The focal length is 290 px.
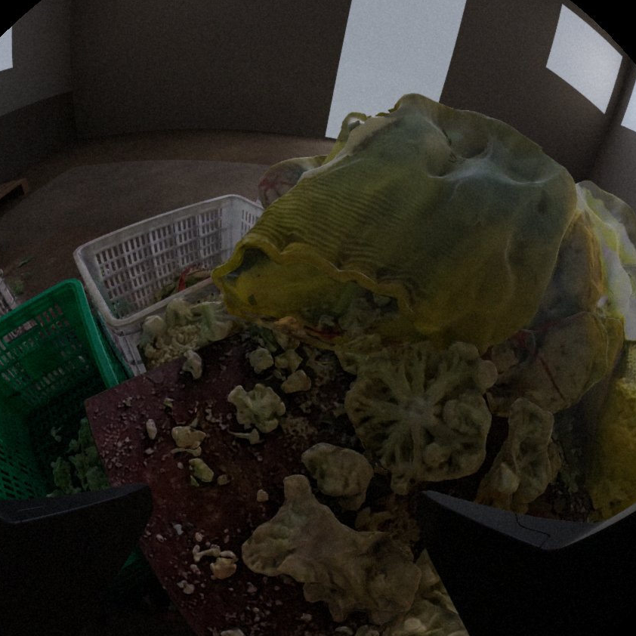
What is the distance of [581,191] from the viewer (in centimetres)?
35.1

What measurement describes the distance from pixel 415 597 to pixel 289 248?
38.5 centimetres

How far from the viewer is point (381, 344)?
44.6cm

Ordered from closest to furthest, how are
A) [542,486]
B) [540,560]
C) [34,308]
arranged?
1. [540,560]
2. [542,486]
3. [34,308]

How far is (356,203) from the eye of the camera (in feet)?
0.946

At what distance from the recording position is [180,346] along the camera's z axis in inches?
16.54

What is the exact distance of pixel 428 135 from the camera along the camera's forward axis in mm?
301

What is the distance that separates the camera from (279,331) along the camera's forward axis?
341 mm

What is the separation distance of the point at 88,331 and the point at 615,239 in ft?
2.904

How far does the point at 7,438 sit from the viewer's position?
0.332 metres

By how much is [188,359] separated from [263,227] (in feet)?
0.632

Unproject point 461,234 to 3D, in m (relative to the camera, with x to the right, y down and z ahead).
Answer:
(0.154, -0.091, 0.283)

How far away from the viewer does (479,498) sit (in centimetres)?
27.7

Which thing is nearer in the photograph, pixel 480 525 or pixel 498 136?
pixel 480 525

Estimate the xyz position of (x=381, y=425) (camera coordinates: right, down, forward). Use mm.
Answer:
(78, 131, 337)

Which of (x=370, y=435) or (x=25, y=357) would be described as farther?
(x=25, y=357)

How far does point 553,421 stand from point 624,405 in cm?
19.6
